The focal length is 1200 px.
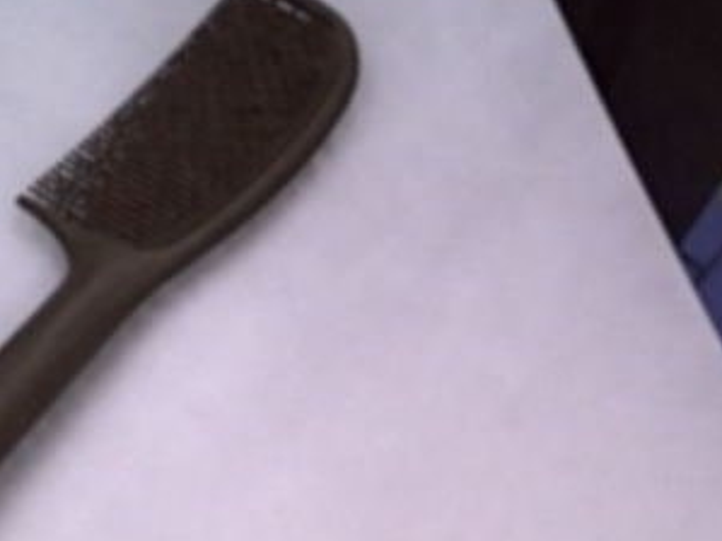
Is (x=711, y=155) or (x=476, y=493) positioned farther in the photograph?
(x=711, y=155)

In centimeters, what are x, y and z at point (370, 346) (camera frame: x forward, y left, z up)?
(30.8, -0.3, -2.0)

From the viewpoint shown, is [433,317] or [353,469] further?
[433,317]

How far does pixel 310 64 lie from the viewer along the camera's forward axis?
1.128 ft

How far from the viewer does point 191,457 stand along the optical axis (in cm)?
28.9

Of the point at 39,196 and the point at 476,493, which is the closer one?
the point at 476,493

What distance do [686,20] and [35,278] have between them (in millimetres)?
426

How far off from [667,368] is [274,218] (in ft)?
0.37

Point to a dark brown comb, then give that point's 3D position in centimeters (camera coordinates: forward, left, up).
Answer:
(288, 76), at (34.0, 2.0, 5.3)

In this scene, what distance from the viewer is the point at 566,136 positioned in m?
0.34

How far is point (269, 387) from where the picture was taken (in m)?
0.30

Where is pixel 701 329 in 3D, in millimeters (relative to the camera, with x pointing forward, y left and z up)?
(319, -91, -16)

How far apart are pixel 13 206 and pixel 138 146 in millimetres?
36

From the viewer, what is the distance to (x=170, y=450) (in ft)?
0.95

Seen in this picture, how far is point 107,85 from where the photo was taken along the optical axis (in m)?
0.34

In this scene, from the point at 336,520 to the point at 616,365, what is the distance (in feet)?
0.28

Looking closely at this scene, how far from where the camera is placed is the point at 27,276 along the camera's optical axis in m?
0.31

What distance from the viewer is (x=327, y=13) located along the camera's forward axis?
1.162 feet
